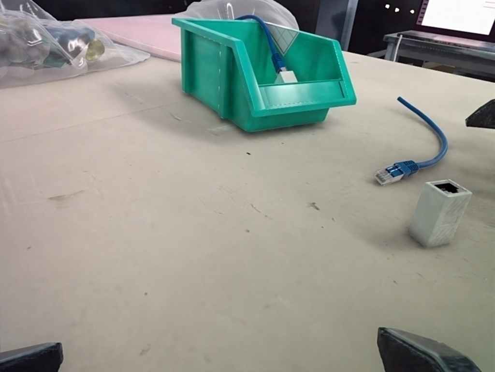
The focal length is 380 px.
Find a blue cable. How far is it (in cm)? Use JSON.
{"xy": [278, 66], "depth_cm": 41.9}
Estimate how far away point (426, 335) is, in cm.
16.2
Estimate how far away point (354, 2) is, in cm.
168.7
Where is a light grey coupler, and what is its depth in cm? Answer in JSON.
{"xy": [444, 217], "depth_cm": 20.8}
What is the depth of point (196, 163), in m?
0.284
